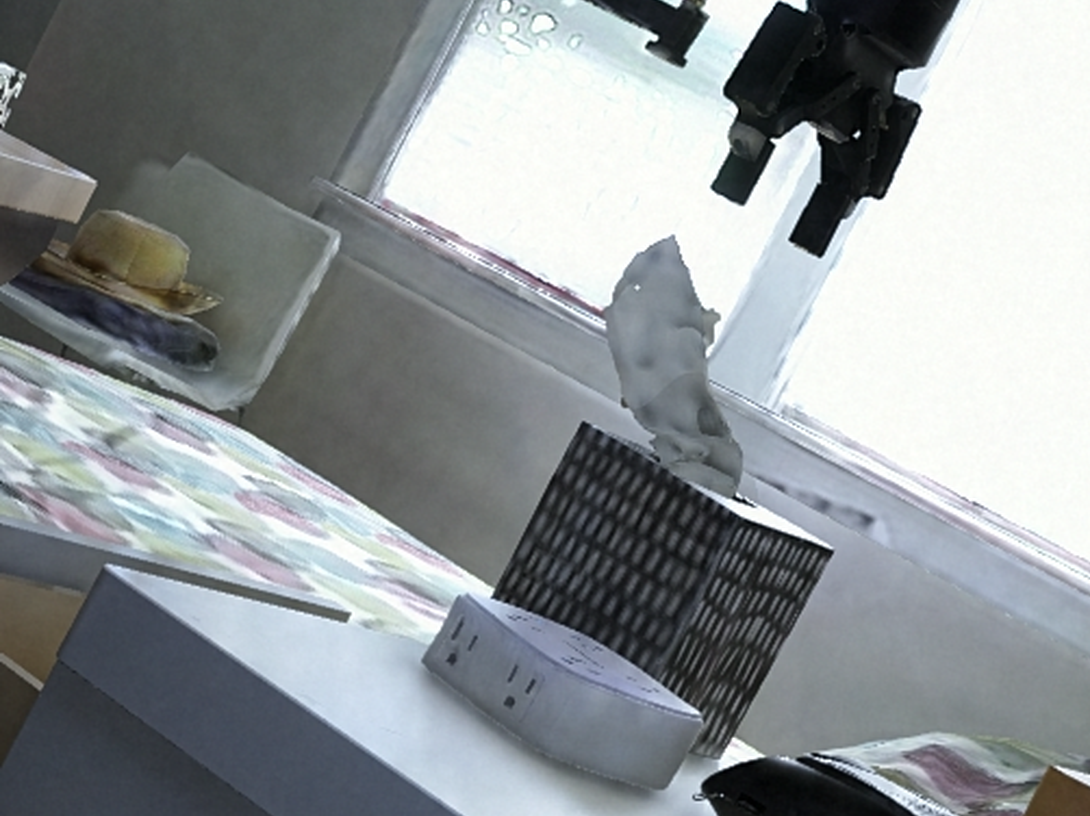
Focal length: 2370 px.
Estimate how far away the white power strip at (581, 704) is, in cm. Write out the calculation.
Physical size: about 12.8 cm
Opposite edges: (443, 625), (682, 761)
Size in pixels = sqrt((682 - 443)^2 + (761 - 625)^2) = 275 px
Depth = focal length * physical size / size in pixels = 2370 * 12.8 / 275 = 110.3 cm
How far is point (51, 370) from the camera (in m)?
3.013
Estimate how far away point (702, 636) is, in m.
1.225
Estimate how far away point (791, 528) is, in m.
1.279
